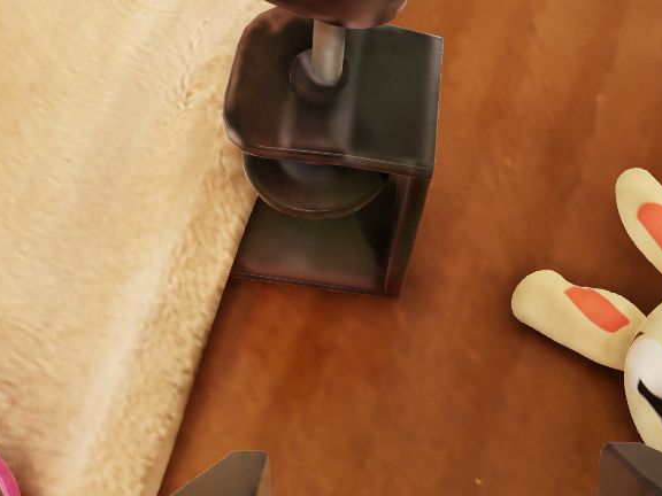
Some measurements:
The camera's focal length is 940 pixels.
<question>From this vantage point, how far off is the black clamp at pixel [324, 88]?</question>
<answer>Roughly 9.5in.</answer>
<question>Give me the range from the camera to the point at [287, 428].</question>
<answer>Roughly 10.8in.</answer>
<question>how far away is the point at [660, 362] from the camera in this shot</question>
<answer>Roughly 9.7in.</answer>
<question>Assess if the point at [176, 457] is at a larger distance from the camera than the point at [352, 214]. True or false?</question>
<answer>False.</answer>
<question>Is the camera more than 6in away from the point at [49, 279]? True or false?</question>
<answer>True.</answer>
